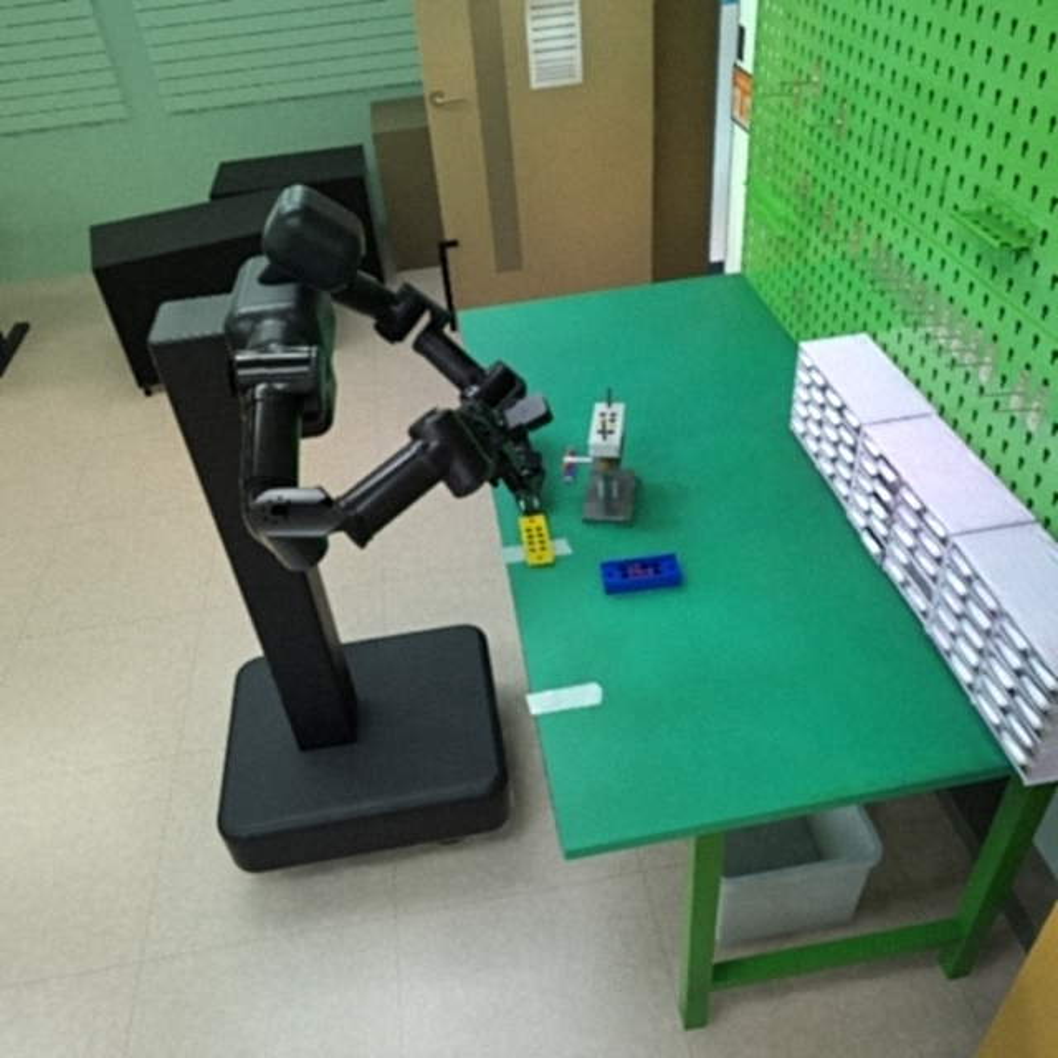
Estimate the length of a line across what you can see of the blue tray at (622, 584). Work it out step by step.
Real size ≈ 15.0 cm
Edge pixels: (601, 578), (679, 569)
Size in pixels = √((679 - 601)² + (578 - 569)²) = 79 px
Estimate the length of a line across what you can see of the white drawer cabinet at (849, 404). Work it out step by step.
Real size ≈ 25.2 cm
Edge pixels: (804, 446), (894, 363)
Size in pixels = √((894 - 804)² + (446 - 363)²) = 122 px
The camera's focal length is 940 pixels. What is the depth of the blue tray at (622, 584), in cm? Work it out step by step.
Depth = focal length × real size / size in pixels = 940 × 15.0 / 79 = 178.5 cm
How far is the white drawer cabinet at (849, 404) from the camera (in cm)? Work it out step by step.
Depth = focal length × real size / size in pixels = 940 × 25.2 / 122 = 194.2 cm
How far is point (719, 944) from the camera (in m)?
2.120
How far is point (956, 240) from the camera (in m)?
1.660
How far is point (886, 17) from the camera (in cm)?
177.7
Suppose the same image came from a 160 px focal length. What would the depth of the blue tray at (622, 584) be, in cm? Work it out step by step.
Depth = focal length × real size / size in pixels = 160 × 15.0 / 79 = 30.4 cm
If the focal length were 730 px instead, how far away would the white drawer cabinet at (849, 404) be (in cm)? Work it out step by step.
Depth = focal length × real size / size in pixels = 730 × 25.2 / 122 = 150.8 cm
